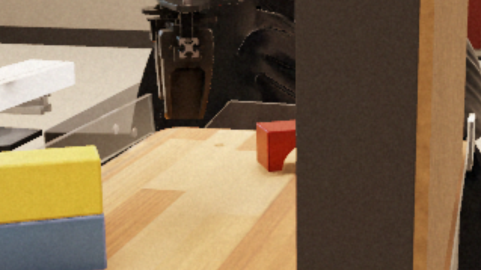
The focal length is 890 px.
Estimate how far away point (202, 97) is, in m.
0.493
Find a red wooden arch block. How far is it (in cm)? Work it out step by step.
Pixel: (269, 138)
Edges: (275, 122), (275, 171)
Span in pixels = 171 − 122 = 49 px
True span ≈ 3.5 cm
Distance = focal length × true span ÷ span in pixels = 890 × 3.5 ÷ 49 = 63.6 cm
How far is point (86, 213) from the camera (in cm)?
43.7
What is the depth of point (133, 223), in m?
0.515
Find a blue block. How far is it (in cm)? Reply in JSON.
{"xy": [50, 255], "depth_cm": 43.5}
